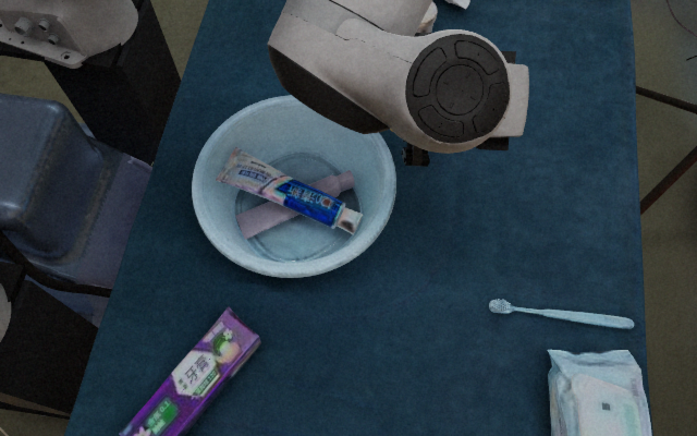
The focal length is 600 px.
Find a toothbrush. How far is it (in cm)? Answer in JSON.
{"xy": [505, 306], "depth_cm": 77.6}
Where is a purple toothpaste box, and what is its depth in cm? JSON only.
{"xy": [205, 382], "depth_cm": 70.5}
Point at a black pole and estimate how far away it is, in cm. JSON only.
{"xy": [687, 164], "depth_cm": 157.5}
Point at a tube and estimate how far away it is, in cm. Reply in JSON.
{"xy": [266, 219], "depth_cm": 81.6}
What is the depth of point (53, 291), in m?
1.055
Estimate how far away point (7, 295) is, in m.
0.776
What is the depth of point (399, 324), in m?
0.777
